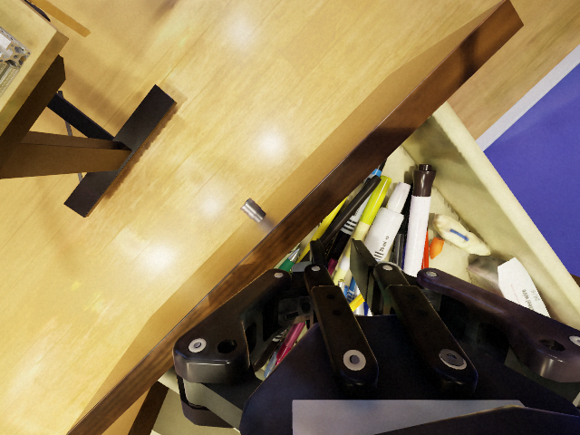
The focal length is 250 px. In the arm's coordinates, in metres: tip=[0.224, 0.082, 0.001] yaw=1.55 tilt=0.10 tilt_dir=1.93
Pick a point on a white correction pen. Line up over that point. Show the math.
White correction pen: pixel (384, 217)
Going straight down, the gripper lands at: (313, 223)
Error right in the image ≈ 0.067 m
Error up in the image ≈ 0.005 m
Image right, in the arm's axes = (cos(yaw), sin(yaw)) = (cos(1.55), sin(1.55)) = (0.021, 1.000)
Image up, in the arm's axes = (-sin(yaw), cos(yaw)) = (-1.000, 0.021)
Move = error right · image right + error up · image up = 0.067 · (0.021, 1.000) + 0.005 · (-1.000, 0.021) = (-0.004, 0.067) m
Target = tip + move = (0.224, 0.082) + (-0.004, 0.067) = (0.220, 0.149) m
Distance to move = √((-0.004)² + 0.067²) = 0.067 m
Lined up before moving (within 0.02 m)? 0.067 ≥ 0.02, so no
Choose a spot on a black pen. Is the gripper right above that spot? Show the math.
Black pen: pixel (376, 178)
Going straight down, the gripper lands at: (313, 223)
Error right in the image ≈ 0.056 m
Error up in the image ≈ 0.042 m
Image right, in the arm's axes = (cos(yaw), sin(yaw)) = (cos(1.55), sin(1.55)) = (0.021, 1.000)
Image up, in the arm's axes = (-sin(yaw), cos(yaw)) = (-1.000, 0.021)
Move = error right · image right + error up · image up = 0.056 · (0.021, 1.000) + 0.042 · (-1.000, 0.021) = (-0.041, 0.057) m
Target = tip + move = (0.224, 0.082) + (-0.041, 0.057) = (0.183, 0.139) m
Distance to move = √((-0.041)² + 0.057²) = 0.070 m
Lined up (within 0.02 m)? 0.070 ≥ 0.02, so no
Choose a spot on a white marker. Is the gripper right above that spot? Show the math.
White marker: pixel (420, 229)
Going straight down, the gripper lands at: (313, 223)
Error right in the image ≈ 0.100 m
Error up in the image ≈ -0.006 m
Image right, in the arm's axes = (cos(yaw), sin(yaw)) = (cos(1.55), sin(1.55)) = (0.021, 1.000)
Image up, in the arm's axes = (-sin(yaw), cos(yaw)) = (-1.000, 0.021)
Move = error right · image right + error up · image up = 0.100 · (0.021, 1.000) + (-0.006) · (-1.000, 0.021) = (0.008, 0.100) m
Target = tip + move = (0.224, 0.082) + (0.008, 0.100) = (0.232, 0.182) m
Distance to move = √(0.008² + 0.100²) = 0.100 m
Lined up (within 0.02 m)? 0.100 ≥ 0.02, so no
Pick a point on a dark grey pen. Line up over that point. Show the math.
Dark grey pen: pixel (399, 251)
Going straight down, the gripper lands at: (313, 223)
Error right in the image ≈ 0.086 m
Error up in the image ≈ -0.030 m
Image right, in the arm's axes = (cos(yaw), sin(yaw)) = (cos(1.55), sin(1.55)) = (0.021, 1.000)
Image up, in the arm's axes = (-sin(yaw), cos(yaw)) = (-1.000, 0.021)
Move = error right · image right + error up · image up = 0.086 · (0.021, 1.000) + (-0.030) · (-1.000, 0.021) = (0.032, 0.085) m
Target = tip + move = (0.224, 0.082) + (0.032, 0.085) = (0.256, 0.167) m
Distance to move = √(0.032² + 0.085²) = 0.091 m
Lined up before moving (within 0.02 m)? 0.091 ≥ 0.02, so no
